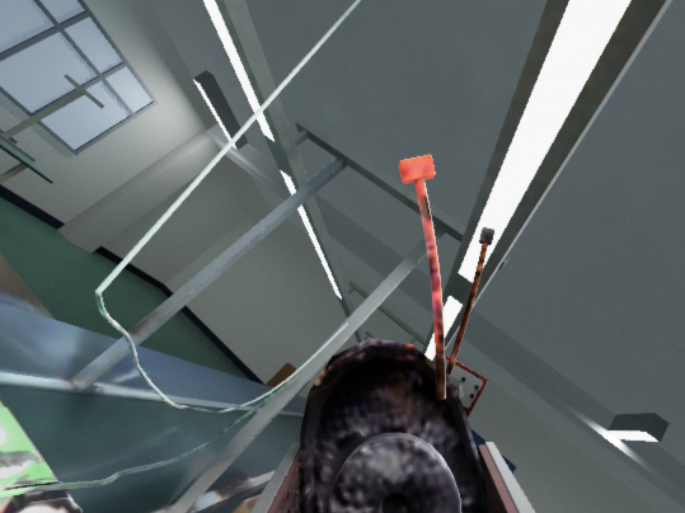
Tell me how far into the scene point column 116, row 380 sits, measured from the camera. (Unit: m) 1.160
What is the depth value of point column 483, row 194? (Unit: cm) 56.0
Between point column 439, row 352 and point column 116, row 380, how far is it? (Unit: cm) 135.8
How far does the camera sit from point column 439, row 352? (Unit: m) 0.104
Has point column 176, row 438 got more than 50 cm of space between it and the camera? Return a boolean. true
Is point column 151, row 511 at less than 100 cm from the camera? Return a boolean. true
